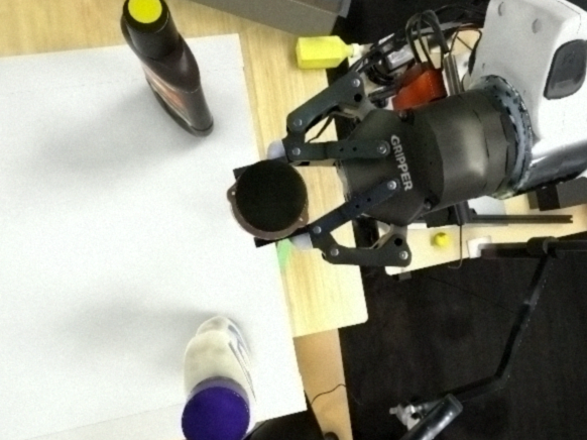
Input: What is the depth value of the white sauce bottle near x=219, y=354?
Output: The z-distance from the camera to the white sauce bottle near x=219, y=354 is 25.9 cm.
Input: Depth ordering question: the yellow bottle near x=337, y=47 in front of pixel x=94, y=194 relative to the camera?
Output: no
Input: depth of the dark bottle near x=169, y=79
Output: The camera is separated from the dark bottle near x=169, y=79 by 27.9 cm.
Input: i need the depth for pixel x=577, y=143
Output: Relative to the camera, pixel x=577, y=143 sits at a depth of 23.3 cm.
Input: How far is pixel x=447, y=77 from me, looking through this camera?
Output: The distance between the lens and pixel x=447, y=77 is 26.9 cm.
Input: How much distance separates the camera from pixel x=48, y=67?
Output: Relative to the camera, pixel x=48, y=67 sits at a depth of 38.8 cm.
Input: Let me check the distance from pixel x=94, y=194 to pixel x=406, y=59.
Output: The segment joining pixel x=94, y=194 and pixel x=406, y=59 has a length of 94.3 cm.
